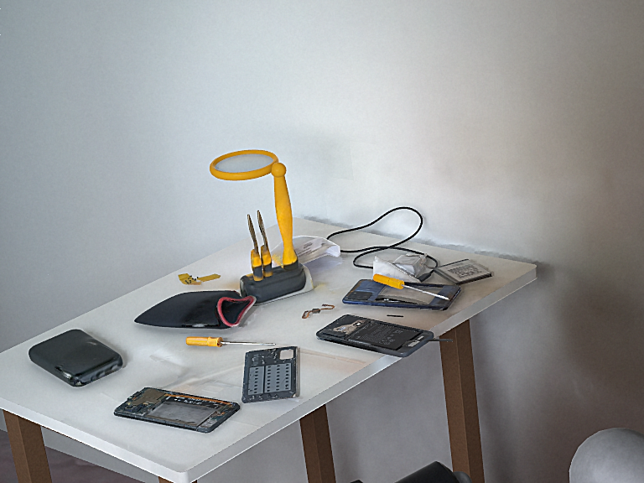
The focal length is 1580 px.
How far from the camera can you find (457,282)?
2306 mm

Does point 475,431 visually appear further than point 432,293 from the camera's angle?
Yes

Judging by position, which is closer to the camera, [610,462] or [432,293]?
[610,462]

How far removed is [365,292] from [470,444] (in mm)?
324

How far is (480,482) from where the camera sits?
8.130ft

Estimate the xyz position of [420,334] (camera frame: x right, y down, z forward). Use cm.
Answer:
(13.5, 12.7, 215.4)

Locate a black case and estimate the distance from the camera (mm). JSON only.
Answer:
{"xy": [59, 353], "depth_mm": 2201}

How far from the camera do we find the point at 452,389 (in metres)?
2.413

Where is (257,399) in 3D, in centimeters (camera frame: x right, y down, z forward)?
(-8.4, 20.4, 203.5)

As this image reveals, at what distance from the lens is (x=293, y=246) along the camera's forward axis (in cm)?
234.1

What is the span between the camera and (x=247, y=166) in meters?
2.303

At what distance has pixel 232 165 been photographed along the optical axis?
2.312 metres

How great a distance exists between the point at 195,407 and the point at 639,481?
871 mm

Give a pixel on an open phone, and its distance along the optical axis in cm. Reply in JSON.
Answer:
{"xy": [196, 416], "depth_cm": 200.8}

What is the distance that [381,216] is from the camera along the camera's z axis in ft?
8.387

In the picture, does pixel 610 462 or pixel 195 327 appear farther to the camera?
pixel 195 327

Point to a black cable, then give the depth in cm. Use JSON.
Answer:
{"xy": [408, 208], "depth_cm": 254.3}

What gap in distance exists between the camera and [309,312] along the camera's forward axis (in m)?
2.272

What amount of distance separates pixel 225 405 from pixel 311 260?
0.468 m

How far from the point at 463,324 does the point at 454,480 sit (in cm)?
82.4

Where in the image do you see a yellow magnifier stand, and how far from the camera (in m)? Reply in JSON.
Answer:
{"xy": [226, 169], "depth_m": 2.302}
